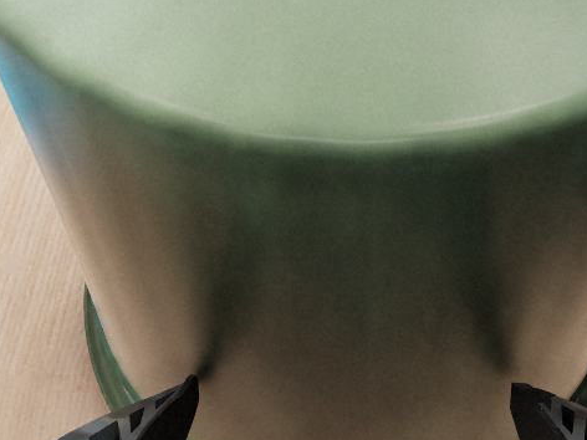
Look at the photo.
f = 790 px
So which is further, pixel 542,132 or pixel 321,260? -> Pixel 321,260
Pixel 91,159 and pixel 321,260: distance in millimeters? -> Approximately 45mm
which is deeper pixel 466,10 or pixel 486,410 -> Pixel 486,410
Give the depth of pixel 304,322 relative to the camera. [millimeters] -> Approximately 162mm
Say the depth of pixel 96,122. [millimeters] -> Approximately 131mm
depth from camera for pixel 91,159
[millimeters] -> Approximately 143mm
